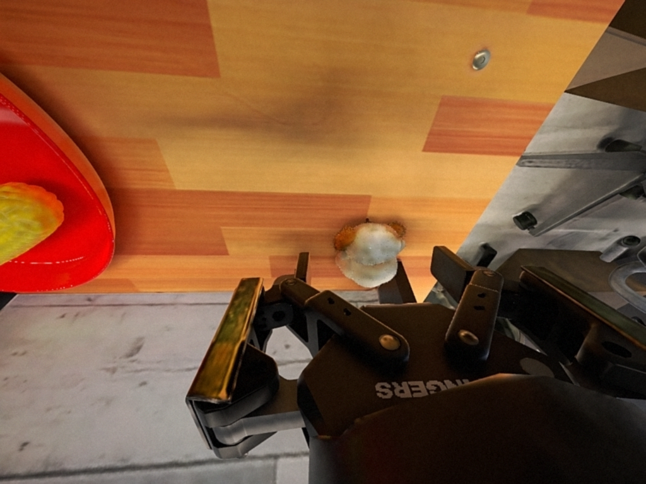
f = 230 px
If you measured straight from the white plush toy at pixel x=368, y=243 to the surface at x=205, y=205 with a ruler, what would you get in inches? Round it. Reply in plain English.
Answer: Taking depth into account, the white plush toy at pixel x=368, y=243 and the surface at x=205, y=205 are 4 inches apart.
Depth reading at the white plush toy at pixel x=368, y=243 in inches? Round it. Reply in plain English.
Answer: Measured from the camera, the white plush toy at pixel x=368, y=243 is 6 inches away.
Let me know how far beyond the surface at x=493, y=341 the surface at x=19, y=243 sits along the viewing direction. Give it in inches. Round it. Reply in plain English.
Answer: From the viewpoint, the surface at x=19, y=243 is farther than the surface at x=493, y=341 by approximately 2 inches.
